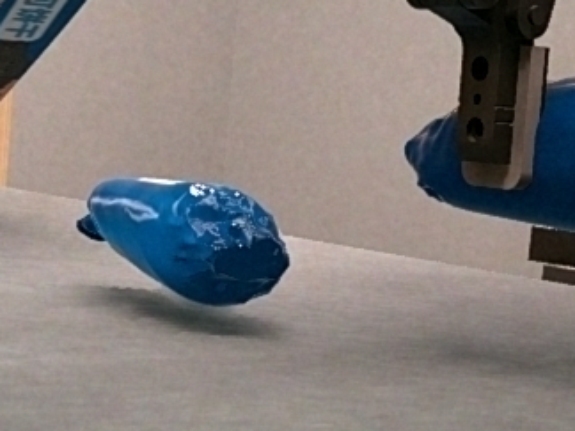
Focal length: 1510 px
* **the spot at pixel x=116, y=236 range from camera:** 481 millimeters
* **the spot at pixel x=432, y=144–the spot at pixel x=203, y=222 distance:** 70 millimeters
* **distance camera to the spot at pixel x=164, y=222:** 449 millimeters
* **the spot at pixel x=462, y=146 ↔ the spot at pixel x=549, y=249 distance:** 396 millimeters
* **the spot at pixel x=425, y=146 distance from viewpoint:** 440 millimeters
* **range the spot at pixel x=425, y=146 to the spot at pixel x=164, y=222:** 80 millimeters
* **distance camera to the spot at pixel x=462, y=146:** 406 millimeters
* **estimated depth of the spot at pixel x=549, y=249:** 790 millimeters
